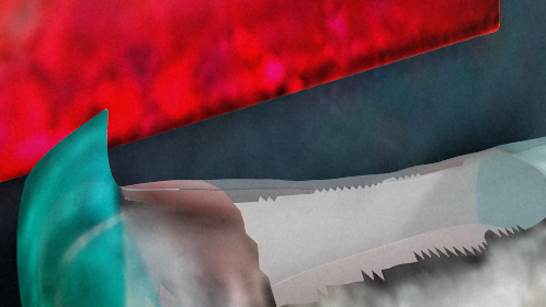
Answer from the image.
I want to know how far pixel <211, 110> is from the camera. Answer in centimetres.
That's 17.0 cm.
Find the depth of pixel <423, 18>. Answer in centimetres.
Maybe 22.3 cm.
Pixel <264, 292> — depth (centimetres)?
Roughly 12.7 cm from the viewpoint.
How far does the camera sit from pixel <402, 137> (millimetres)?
Around 234 mm.
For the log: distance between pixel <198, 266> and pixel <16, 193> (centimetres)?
My estimate is 4.4 cm.
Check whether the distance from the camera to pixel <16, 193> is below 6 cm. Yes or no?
No
